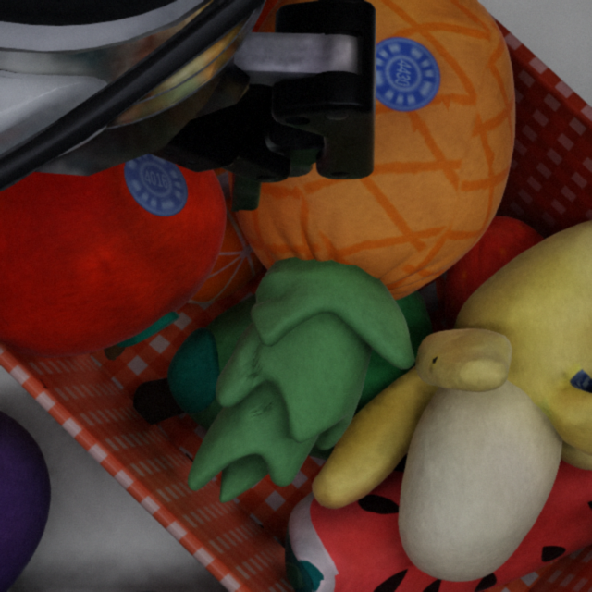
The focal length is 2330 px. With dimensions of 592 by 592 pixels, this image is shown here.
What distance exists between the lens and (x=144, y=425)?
73.9 cm

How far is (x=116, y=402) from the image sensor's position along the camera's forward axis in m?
0.730

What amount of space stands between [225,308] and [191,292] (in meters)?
0.087

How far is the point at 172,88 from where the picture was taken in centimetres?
43.9

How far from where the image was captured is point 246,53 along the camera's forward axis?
53.0 centimetres

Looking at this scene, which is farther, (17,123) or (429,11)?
(429,11)

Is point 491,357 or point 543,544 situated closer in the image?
point 491,357

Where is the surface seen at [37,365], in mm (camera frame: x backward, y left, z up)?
(-683, 76, -20)

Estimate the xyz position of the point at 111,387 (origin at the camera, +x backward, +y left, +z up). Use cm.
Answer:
(-74.7, 5.9, -2.9)

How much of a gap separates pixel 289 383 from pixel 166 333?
118 mm

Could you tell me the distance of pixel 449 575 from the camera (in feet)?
2.193

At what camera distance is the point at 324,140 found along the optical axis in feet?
1.812

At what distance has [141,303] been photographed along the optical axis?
664 millimetres

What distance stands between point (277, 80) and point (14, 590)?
27.9 centimetres

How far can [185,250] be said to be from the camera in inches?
26.09

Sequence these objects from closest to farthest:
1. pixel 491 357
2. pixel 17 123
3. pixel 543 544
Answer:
pixel 17 123
pixel 491 357
pixel 543 544

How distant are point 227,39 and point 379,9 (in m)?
0.229
